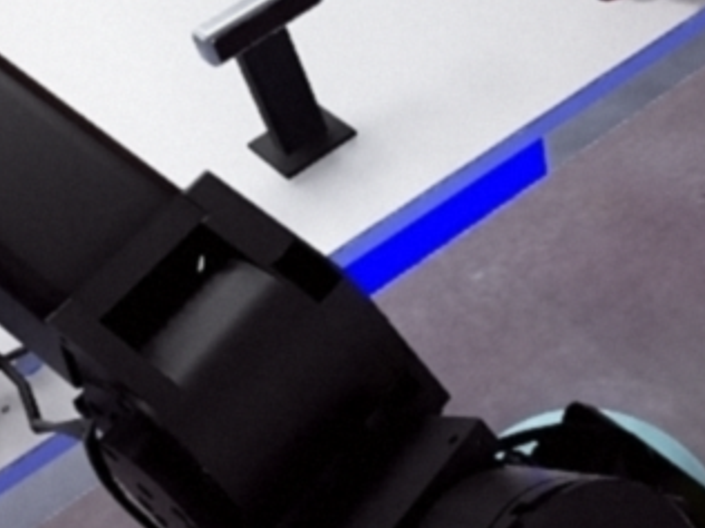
### Let me know the depth of the point at (41, 148). In mm, please. Number only.
324

### Identify whichever of the point at (576, 448) and the point at (391, 121) lies farther from the camera.
point at (391, 121)

### Which has the larger depth value, the point at (402, 128) or the point at (701, 491)?
point at (402, 128)

### Determine whether the point at (14, 408) is located at a distance greater than 500mm from the camera.
yep

### Less than 2000mm between the lens and the point at (175, 139)?
yep

### For the log: distance between the point at (391, 121) and the point at (14, 408)? In mm, please. Number only.
312

### need distance the point at (41, 148) to the point at (701, 491)
In mm, please. Number only.
271

